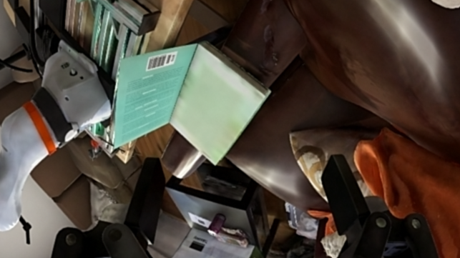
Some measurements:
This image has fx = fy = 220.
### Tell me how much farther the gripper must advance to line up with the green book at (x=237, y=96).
251 mm

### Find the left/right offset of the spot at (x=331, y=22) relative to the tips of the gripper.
right 109 mm

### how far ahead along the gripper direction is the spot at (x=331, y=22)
146 mm

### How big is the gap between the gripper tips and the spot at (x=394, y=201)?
253 mm

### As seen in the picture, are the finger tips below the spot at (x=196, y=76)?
yes

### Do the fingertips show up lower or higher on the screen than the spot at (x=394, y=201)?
higher

